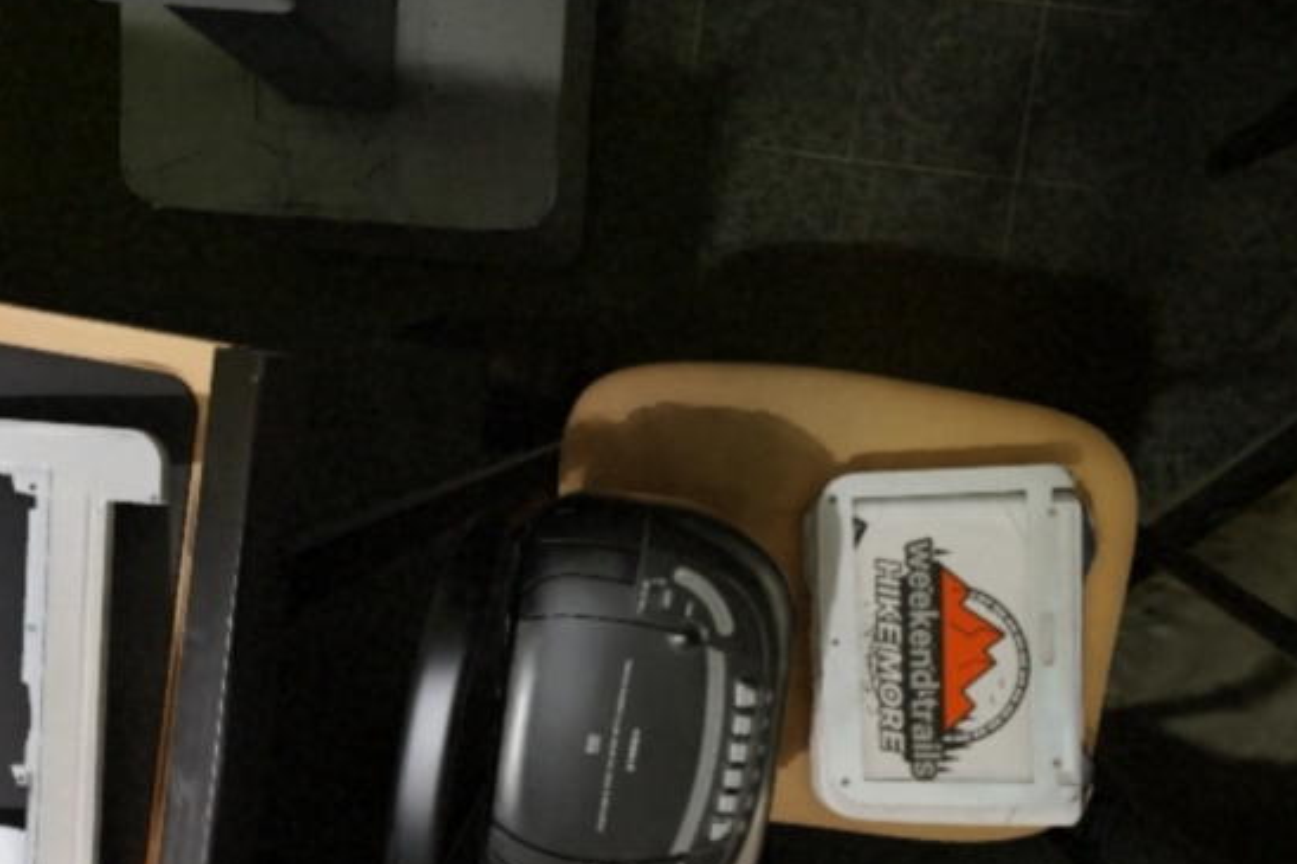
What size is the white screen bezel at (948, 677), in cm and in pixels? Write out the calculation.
True size ~ 26.0 cm
Opposite edges: (945, 468), (950, 804)
Size in the image = sqrt((950 - 945)**2 + (804 - 468)**2) = 336 px
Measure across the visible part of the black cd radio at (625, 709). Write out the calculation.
True size ~ 17.5 cm
Opposite edges: (494, 695), (783, 728)
Size in the image = sqrt((783 - 494)**2 + (728 - 695)**2) = 291 px
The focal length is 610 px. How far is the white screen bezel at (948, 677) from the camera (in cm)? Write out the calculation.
Depth = focal length * true size / size in the image = 610 * 26.0 / 336 = 47.2 cm
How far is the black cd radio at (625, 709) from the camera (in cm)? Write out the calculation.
Depth = focal length * true size / size in the image = 610 * 17.5 / 291 = 36.7 cm
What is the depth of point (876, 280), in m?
0.93
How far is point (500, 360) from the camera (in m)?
0.95
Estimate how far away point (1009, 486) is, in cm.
45.4
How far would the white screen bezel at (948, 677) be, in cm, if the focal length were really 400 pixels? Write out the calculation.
Depth = focal length * true size / size in the image = 400 * 26.0 / 336 = 31.0 cm
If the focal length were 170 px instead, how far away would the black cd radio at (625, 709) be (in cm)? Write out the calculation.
Depth = focal length * true size / size in the image = 170 * 17.5 / 291 = 10.2 cm
